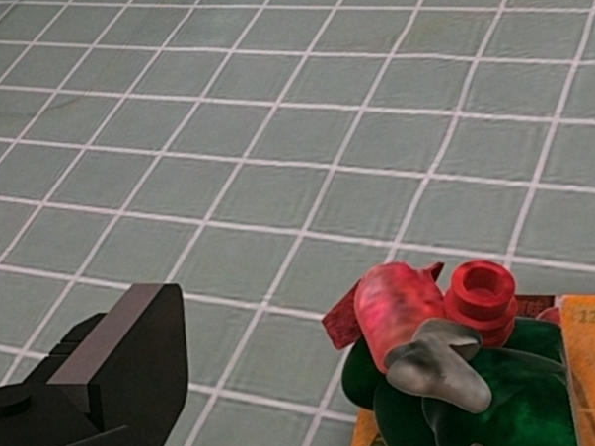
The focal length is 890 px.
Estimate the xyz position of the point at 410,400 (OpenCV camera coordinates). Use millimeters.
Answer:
(30, 47, 238)

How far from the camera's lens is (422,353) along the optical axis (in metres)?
0.194

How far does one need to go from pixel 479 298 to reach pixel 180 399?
0.095 metres

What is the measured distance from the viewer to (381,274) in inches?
9.82

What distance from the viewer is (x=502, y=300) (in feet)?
0.721

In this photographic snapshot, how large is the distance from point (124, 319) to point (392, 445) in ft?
0.402

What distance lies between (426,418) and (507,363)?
0.084 ft

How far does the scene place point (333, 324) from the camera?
278 mm

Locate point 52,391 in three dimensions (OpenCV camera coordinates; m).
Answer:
(-0.029, 0.020, 0.112)

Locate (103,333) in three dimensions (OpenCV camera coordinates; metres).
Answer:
(-0.027, 0.015, 0.130)

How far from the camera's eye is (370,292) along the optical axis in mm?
245

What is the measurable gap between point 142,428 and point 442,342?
3.48 inches

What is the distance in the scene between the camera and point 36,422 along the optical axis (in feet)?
0.346

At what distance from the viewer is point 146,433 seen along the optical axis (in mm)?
134

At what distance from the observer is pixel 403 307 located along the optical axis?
0.234 meters

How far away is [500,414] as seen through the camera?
0.656 feet

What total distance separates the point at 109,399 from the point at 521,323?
16.0 cm

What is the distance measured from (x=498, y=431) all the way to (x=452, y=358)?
0.86 inches
